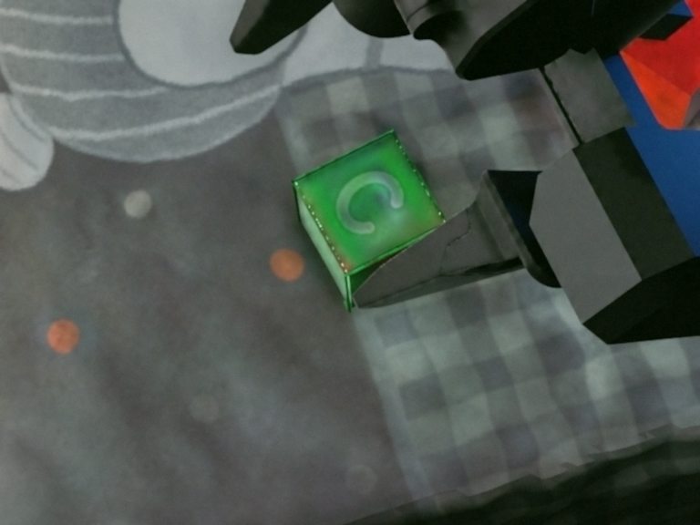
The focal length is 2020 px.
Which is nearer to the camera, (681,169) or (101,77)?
(681,169)

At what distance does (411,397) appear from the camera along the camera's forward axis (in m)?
0.56

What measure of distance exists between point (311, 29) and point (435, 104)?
45 millimetres

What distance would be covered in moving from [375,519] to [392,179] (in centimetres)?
9.3

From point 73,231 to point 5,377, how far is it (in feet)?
0.15

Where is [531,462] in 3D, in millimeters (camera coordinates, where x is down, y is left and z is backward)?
(55, -50, -554)

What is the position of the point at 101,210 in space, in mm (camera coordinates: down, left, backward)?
(-15, 71, -580)

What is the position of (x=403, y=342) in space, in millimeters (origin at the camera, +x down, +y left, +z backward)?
(22, -15, -564)

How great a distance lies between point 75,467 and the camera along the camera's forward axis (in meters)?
0.55

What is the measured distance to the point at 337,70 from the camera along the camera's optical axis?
1.945 feet

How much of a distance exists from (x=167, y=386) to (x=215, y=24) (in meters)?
0.11

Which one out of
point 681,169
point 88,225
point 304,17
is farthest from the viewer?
point 88,225

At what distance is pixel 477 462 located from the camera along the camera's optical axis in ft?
1.81

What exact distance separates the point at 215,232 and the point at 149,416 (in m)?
0.06

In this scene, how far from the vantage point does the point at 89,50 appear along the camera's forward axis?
597mm

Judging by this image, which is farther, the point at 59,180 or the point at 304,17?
the point at 59,180

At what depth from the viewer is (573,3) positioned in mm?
399

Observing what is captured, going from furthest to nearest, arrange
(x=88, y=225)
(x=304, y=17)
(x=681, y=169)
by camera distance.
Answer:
1. (x=88, y=225)
2. (x=304, y=17)
3. (x=681, y=169)

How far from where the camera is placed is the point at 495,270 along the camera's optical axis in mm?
498

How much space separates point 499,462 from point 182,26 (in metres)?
0.16

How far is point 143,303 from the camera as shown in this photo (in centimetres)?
56.7

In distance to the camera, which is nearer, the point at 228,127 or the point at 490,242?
the point at 490,242

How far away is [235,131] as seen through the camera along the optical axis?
1.930 feet
